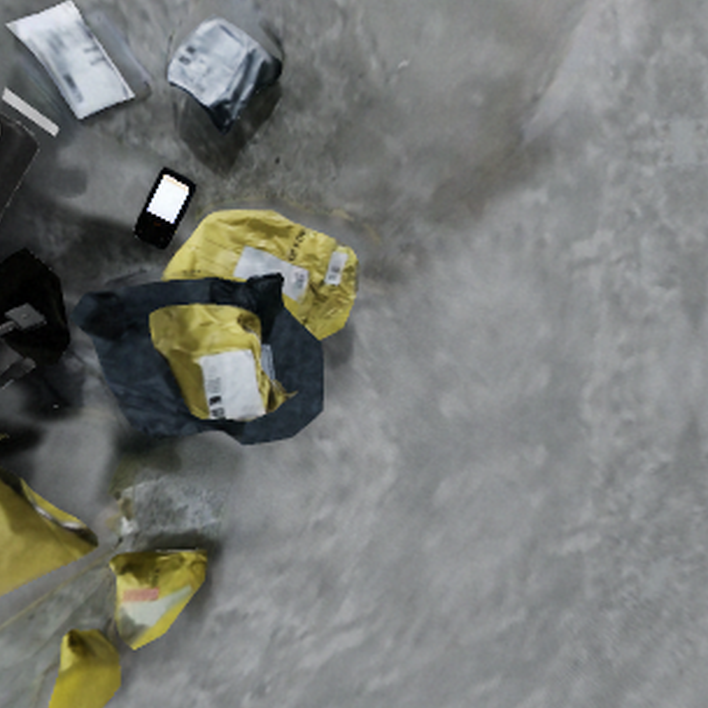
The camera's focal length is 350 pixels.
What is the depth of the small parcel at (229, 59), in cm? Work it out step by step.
Physical span ~ 17.5 cm
Opposite edges: (193, 100), (250, 37)
Span in pixels = sqrt((250 - 193)**2 + (100 - 37)**2) = 85 px
Distance from the camera = focal length * physical span / span in pixels = 350 * 17.5 / 85 = 72.1 cm
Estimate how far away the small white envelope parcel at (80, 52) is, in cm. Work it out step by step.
Physical span ~ 11.4 cm
Opposite edges: (49, 74), (97, 41)
Span in pixels = sqrt((97 - 49)**2 + (74 - 41)**2) = 58 px
Distance from the camera = focal length * physical span / span in pixels = 350 * 11.4 / 58 = 68.8 cm
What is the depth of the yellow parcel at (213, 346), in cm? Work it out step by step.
Physical span ~ 23.0 cm
Opposite edges: (192, 305), (251, 419)
Span in pixels = sqrt((251 - 192)**2 + (419 - 305)**2) = 128 px
Distance from the camera = focal length * physical span / span in pixels = 350 * 23.0 / 128 = 62.9 cm
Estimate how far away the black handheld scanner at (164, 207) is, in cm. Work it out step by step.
Physical span ~ 16.9 cm
Opposite edges: (146, 244), (181, 174)
Span in pixels = sqrt((181 - 146)**2 + (244 - 174)**2) = 78 px
Distance from the camera = focal length * physical span / span in pixels = 350 * 16.9 / 78 = 75.8 cm
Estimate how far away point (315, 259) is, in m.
0.787
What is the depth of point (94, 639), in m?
0.762
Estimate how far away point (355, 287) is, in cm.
81.1
